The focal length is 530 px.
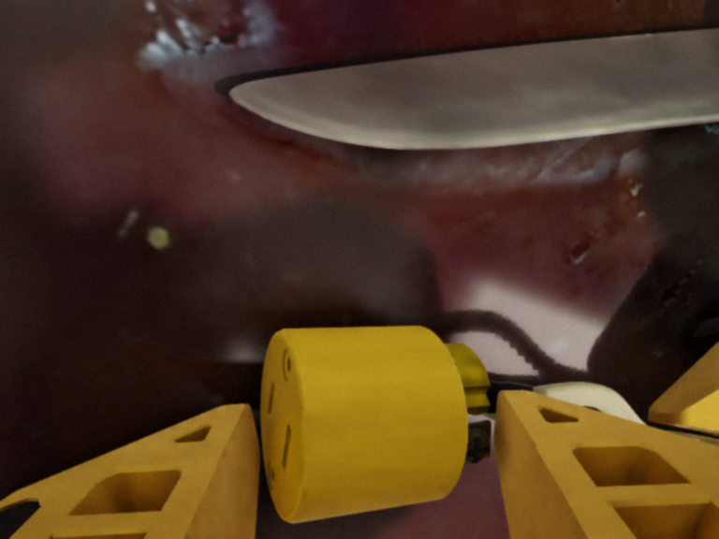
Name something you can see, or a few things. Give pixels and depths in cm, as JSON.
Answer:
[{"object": "yellow electrical connector", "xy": [418, 389], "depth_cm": 8.4}, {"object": "large knife", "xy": [358, 113], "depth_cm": 9.3}]

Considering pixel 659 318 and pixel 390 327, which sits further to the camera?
pixel 659 318

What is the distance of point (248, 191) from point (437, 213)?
4.2 centimetres

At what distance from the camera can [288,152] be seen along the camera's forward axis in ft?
0.333

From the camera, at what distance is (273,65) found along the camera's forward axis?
99 millimetres

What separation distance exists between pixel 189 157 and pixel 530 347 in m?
0.090

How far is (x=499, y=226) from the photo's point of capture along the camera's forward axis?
123mm

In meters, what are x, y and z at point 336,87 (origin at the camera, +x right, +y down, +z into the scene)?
(-0.004, -0.033, 0.095)

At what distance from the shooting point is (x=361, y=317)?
11.1 centimetres

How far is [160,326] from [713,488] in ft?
0.278

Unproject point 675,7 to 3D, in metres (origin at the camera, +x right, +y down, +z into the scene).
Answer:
(0.083, -0.069, 0.139)

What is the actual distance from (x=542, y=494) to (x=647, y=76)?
0.095 m

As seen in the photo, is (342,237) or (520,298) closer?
(342,237)

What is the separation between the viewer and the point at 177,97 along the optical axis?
0.304 feet

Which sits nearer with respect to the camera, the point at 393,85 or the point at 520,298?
the point at 393,85

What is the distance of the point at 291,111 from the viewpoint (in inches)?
3.54

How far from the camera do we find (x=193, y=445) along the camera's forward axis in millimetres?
75

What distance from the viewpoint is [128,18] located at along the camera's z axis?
88 millimetres
